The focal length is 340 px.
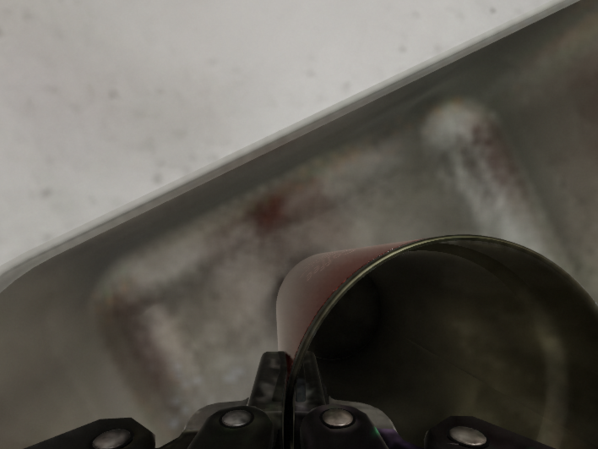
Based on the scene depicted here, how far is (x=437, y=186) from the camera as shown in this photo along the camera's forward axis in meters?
0.25

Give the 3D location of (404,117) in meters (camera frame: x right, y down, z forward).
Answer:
(0.071, -0.073, 0.231)

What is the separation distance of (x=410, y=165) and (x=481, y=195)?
0.06 metres

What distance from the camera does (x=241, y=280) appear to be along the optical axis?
22.7 cm

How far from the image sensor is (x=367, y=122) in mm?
199

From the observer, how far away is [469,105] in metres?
0.23

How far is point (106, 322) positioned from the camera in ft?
0.63

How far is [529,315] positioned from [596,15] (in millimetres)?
134

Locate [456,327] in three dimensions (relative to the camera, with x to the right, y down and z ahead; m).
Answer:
(0.067, 0.043, 0.146)

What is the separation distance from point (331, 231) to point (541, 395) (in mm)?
149

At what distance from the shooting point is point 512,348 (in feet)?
0.39

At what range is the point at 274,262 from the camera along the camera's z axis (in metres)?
0.23

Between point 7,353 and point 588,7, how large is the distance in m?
0.26

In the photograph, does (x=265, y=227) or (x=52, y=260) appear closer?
(x=52, y=260)

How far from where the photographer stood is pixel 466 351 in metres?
0.14

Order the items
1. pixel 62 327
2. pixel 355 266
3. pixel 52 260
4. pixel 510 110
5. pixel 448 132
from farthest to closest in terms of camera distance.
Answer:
pixel 448 132, pixel 510 110, pixel 62 327, pixel 52 260, pixel 355 266

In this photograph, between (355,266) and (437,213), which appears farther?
(437,213)

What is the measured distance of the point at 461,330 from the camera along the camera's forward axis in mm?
143

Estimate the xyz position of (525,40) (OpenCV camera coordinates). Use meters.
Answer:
(0.110, -0.089, 0.167)

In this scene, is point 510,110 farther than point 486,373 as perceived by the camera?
Yes

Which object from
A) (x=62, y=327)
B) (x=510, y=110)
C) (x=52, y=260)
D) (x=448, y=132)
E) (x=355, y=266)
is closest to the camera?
(x=355, y=266)

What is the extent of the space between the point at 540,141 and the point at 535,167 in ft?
0.06

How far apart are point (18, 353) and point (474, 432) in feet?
0.50
